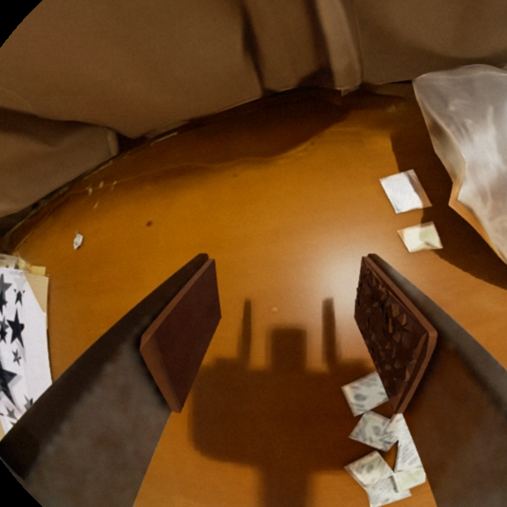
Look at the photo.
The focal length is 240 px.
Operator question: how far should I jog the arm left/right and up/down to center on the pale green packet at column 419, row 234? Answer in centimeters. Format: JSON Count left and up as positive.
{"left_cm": -10.8, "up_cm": 0.1}
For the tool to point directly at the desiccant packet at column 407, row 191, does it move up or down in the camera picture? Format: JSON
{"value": "up"}
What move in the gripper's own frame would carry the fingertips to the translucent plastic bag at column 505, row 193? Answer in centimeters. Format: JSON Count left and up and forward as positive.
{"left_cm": -13.8, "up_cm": 4.4, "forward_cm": 3.2}
